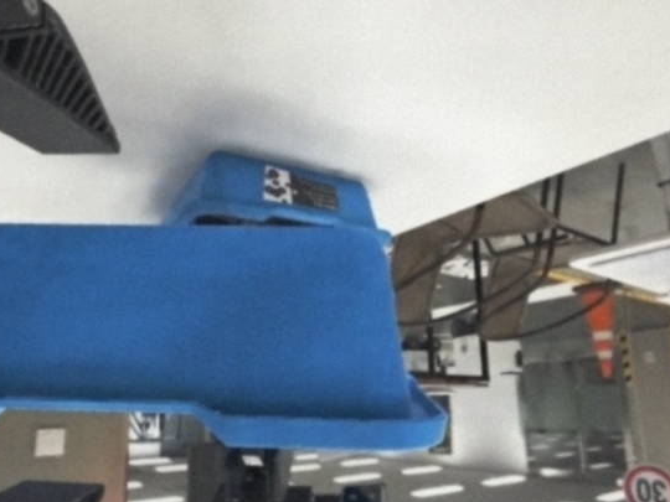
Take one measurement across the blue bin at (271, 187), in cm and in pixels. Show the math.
Real size ≈ 21.1 cm
Edges: (183, 186), (370, 204)
Size in the image = √((370 − 183)² + (204 − 186)²) = 188 px
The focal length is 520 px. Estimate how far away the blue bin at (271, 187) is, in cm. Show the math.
Depth = focal length × real size / size in the image = 520 × 21.1 / 188 = 58.4 cm
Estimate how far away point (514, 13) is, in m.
0.354
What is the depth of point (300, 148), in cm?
53.6
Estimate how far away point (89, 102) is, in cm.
15.0
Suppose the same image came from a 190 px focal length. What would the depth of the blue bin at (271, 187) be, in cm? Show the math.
Depth = focal length × real size / size in the image = 190 × 21.1 / 188 = 21.3 cm
